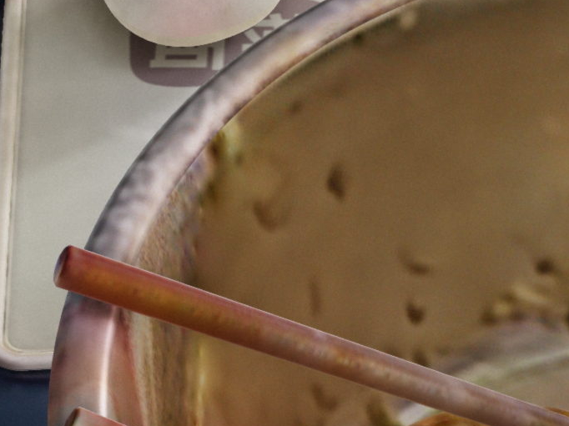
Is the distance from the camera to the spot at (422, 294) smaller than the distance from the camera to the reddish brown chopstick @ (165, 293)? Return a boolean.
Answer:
false
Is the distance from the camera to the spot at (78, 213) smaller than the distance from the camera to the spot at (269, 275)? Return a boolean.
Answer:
false
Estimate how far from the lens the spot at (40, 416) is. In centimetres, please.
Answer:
~53.2 cm
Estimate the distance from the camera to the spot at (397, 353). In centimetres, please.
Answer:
~52.2 cm
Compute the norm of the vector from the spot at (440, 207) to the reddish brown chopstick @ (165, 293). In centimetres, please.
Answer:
~12.7 cm
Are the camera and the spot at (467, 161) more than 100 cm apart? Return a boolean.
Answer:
false
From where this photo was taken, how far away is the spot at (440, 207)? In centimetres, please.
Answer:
~51.4 cm
